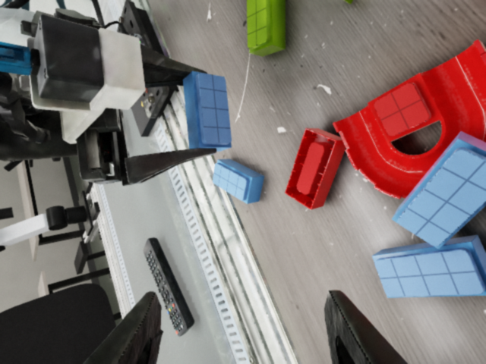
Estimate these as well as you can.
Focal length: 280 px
Robot, how far forward along the approach axis is the green toy brick located at (273, 23) from your fingertips?
approx. 24.1 cm
Robot, how far forward along the approach axis is the red toy brick located at (316, 154) from your fingertips?
approx. 15.5 cm
Robot, how far forward along the approach axis is the long blue toy brick located at (405, 269) from your fingertips?
approx. 7.3 cm
Robot, how far forward along the approach axis is the black remote control located at (171, 287) from your fingertips?
approx. 25.7 cm
Robot, how far forward along the approach axis is pixel (399, 321) from your fingertips?
approx. 7.4 cm
